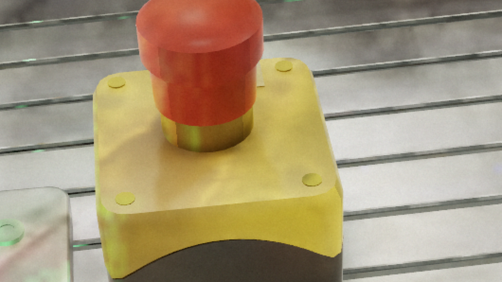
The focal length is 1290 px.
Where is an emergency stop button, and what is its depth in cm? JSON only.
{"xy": [230, 244], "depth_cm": 38.4}
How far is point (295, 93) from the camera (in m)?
0.416
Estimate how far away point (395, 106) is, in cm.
51.0
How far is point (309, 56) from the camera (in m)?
0.539
